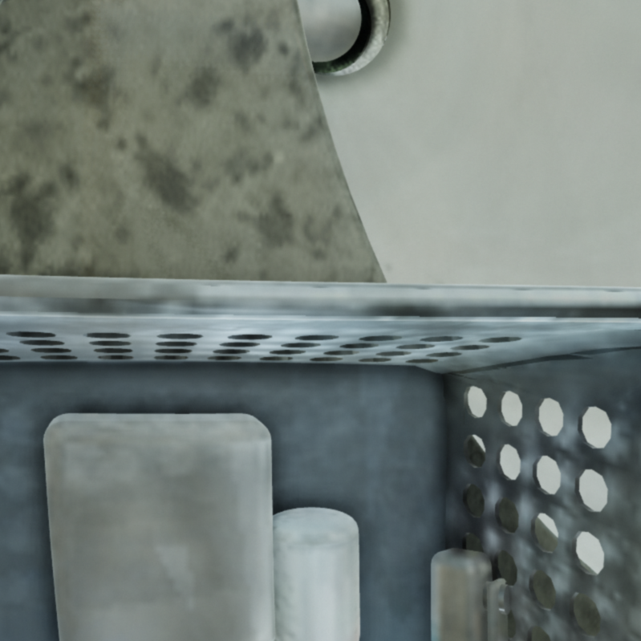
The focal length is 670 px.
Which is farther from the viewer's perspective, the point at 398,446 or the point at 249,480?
the point at 398,446

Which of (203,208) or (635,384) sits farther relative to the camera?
(203,208)

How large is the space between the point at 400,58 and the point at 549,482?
18.4cm

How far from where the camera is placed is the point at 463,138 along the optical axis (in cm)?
30.0

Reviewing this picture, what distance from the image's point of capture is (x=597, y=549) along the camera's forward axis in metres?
0.222

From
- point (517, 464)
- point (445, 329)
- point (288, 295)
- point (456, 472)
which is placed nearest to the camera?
point (288, 295)

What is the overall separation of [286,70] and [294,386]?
63 mm

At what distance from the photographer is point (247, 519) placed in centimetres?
11.1

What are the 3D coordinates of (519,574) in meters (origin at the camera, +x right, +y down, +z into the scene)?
(0.036, 0.046, 0.124)

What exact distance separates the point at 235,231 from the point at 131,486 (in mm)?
54

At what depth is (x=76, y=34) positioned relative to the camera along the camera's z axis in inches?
4.82

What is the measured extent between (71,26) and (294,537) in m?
0.102

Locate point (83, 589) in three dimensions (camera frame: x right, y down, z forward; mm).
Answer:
(-39, 45, 105)

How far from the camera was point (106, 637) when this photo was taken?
0.351 feet

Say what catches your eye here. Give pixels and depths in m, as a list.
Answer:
- white floss box (178, 586): 0.109 m

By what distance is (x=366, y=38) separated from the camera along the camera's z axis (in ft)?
0.980

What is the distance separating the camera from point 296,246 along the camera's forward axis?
5.33 inches

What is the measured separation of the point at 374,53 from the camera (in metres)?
0.297
